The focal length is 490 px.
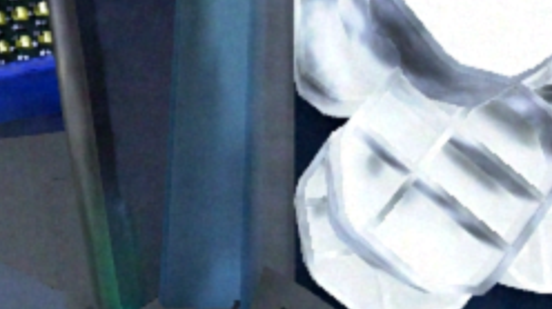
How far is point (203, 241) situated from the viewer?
61 millimetres

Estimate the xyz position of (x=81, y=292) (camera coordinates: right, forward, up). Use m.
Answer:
(-0.326, 0.828, -0.231)

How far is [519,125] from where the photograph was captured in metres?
0.10

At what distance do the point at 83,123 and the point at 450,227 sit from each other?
129mm

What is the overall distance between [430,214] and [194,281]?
0.05 m

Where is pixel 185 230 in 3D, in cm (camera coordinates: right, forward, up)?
(-1.1, 6.1, -0.9)

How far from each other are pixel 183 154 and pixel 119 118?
11.8cm

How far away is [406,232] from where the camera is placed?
3.72 inches

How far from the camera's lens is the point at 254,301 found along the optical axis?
0.207 ft

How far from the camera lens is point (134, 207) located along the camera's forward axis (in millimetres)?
168

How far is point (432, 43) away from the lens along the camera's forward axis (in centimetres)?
8.0

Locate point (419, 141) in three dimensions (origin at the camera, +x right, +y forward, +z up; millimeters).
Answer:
(29, 99, 3)

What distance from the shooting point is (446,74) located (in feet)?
0.27

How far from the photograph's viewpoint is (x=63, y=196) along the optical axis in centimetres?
84.4

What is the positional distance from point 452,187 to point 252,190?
0.167 feet

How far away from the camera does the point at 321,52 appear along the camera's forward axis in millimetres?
116

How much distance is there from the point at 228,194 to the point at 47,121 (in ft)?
3.15
